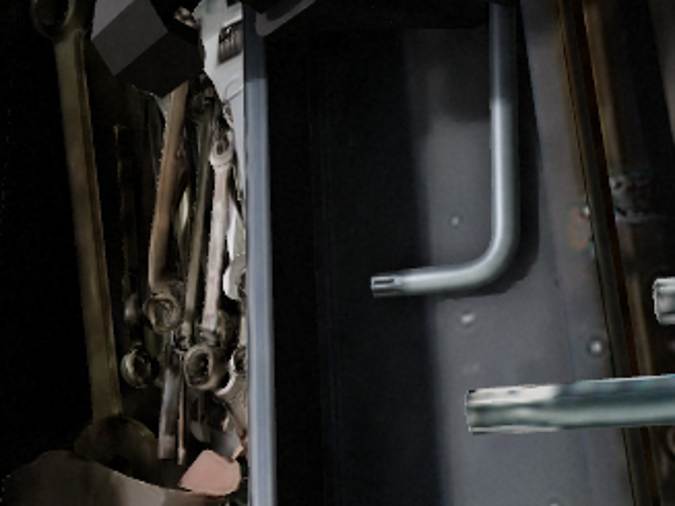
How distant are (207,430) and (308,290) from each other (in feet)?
0.575

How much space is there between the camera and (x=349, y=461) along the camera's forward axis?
243 mm

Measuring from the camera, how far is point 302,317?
0.254 metres

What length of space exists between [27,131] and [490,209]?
27.4 centimetres

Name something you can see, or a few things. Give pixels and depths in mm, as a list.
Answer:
- spanner (67, 42): 431 mm
- long screwdriver rods (548, 409): 101 mm
- curved sheet (56, 504): 341 mm

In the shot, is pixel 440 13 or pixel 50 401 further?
pixel 50 401

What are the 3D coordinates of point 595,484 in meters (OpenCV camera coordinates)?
(0.057, 0.051, 0.167)

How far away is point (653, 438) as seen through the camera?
19.3 centimetres

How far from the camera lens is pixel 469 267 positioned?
0.777ft

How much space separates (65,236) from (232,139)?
0.106m

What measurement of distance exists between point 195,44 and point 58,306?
0.213 m

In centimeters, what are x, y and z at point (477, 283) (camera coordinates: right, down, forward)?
(4.3, 1.0, 23.7)

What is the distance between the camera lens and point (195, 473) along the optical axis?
1.119 feet

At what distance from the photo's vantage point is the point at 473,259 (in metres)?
0.247

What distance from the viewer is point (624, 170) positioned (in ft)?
0.716

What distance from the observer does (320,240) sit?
0.275 m
